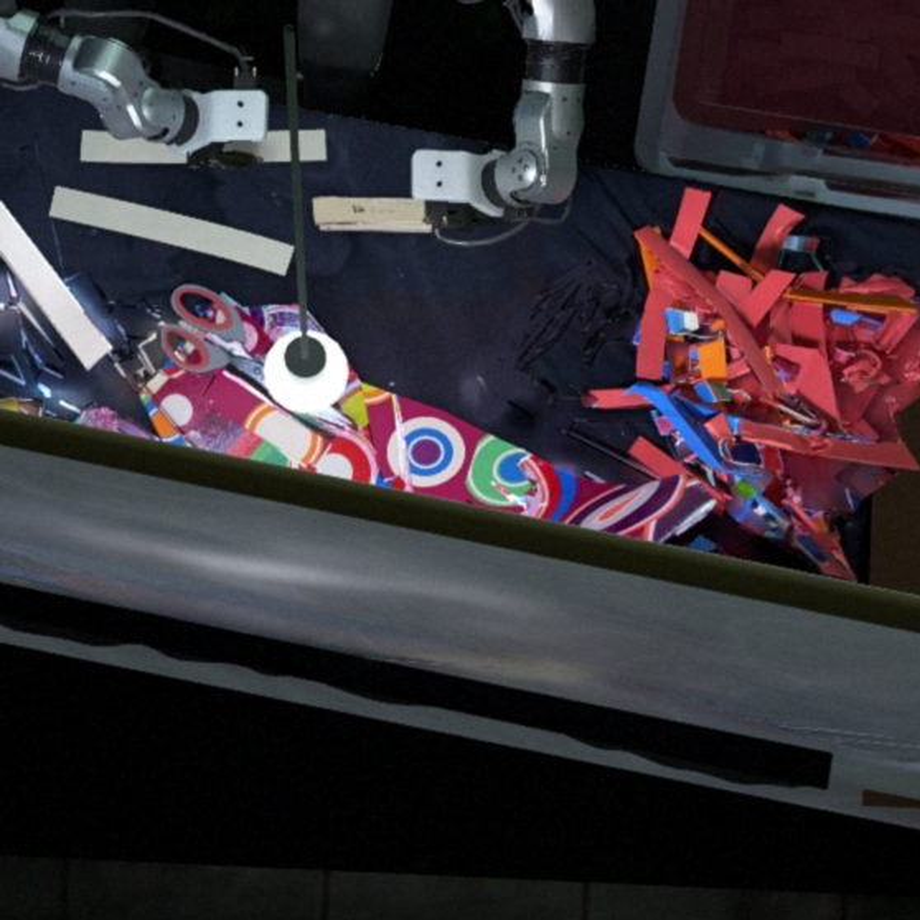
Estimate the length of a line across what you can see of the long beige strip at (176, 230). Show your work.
Physical span: about 24.6 cm
Edge pixels: (52, 199), (289, 259)
Apparent span = sqrt((289 - 52)^2 + (259 - 199)^2) = 244 px
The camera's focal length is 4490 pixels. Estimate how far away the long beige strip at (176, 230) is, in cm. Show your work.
Depth = focal length * physical span / apparent span = 4490 * 24.6 / 244 = 452.7 cm
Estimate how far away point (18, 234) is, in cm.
451.4
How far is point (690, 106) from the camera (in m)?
4.852
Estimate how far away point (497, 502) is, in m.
4.467
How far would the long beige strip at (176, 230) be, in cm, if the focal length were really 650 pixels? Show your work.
Depth = focal length * physical span / apparent span = 650 * 24.6 / 244 = 65.5 cm
